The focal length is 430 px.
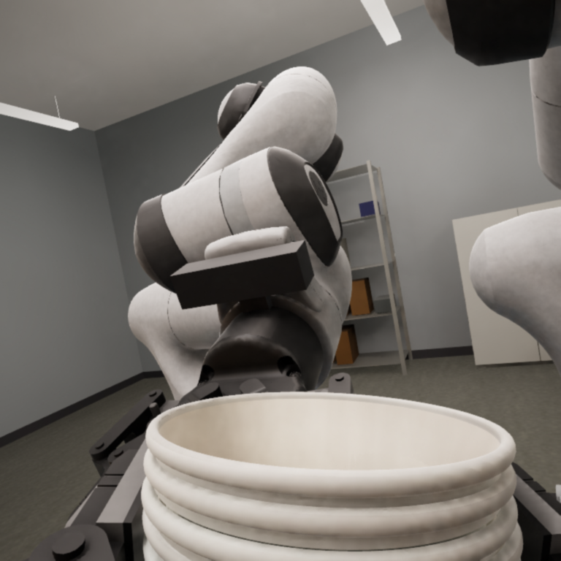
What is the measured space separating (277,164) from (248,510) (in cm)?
30.6

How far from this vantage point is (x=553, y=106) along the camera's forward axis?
0.987 feet

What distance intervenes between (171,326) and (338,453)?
0.50 meters

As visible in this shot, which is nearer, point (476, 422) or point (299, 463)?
point (476, 422)

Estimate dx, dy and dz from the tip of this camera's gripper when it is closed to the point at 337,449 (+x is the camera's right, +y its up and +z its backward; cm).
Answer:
(0.8, 0.2, -0.2)

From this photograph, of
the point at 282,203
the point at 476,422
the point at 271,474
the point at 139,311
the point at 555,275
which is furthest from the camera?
the point at 139,311

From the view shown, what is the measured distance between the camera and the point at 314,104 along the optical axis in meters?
0.52

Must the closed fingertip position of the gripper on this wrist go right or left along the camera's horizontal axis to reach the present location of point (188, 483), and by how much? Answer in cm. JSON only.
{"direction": "left", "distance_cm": 2.3}

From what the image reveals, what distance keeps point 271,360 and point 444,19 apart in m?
0.20

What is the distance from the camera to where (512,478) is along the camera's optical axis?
0.238ft

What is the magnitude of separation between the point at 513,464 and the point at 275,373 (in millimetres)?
171

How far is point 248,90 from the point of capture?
2.194 feet

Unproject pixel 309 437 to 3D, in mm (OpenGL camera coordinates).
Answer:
(8, -45, -124)

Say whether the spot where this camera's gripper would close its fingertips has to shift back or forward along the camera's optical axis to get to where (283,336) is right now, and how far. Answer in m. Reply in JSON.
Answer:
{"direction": "forward", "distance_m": 0.154}

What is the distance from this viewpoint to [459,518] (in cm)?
6.1

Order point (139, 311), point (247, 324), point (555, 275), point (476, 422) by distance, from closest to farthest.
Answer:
point (476, 422)
point (247, 324)
point (555, 275)
point (139, 311)

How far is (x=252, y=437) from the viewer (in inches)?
4.72

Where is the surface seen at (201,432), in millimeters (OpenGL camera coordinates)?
(-20, -38, -110)

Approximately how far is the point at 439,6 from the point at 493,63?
41 millimetres

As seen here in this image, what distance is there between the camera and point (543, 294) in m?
0.40

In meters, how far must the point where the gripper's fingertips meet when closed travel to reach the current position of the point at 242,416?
0.02

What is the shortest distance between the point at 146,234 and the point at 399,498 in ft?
1.14

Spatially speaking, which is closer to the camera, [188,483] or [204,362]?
[188,483]

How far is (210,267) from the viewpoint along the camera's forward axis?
0.926 ft

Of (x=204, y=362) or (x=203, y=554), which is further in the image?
(x=204, y=362)

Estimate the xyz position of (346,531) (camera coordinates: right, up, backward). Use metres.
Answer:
(0.009, -0.033, -0.058)

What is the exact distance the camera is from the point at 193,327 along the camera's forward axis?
0.57 m
